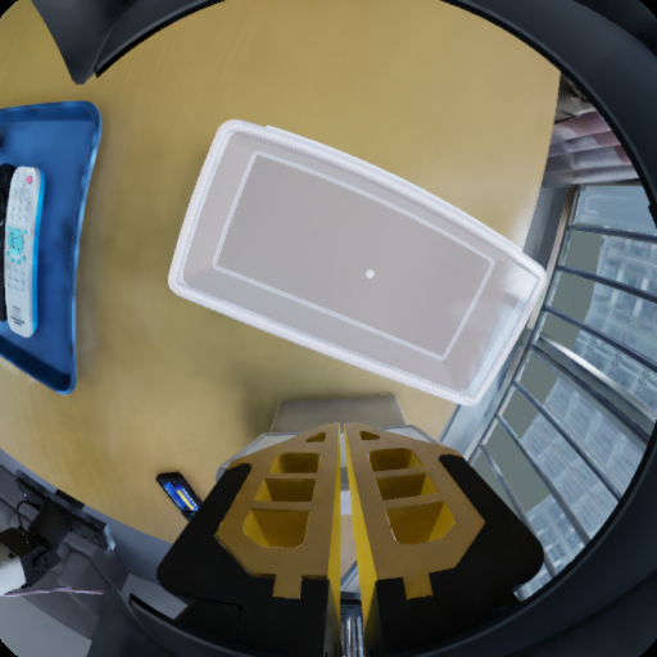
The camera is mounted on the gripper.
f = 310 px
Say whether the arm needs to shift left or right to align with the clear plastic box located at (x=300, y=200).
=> left
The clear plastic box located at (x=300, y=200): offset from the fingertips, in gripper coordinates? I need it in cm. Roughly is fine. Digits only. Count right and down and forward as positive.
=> (-2, -7, 7)
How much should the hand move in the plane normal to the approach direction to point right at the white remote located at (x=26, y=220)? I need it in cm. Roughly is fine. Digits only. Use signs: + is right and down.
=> (-25, -8)
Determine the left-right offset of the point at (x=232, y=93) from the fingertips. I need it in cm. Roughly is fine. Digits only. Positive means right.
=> -7
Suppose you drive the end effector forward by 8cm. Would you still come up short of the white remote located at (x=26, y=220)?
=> yes
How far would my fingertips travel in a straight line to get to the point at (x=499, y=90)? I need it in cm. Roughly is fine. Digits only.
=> 24
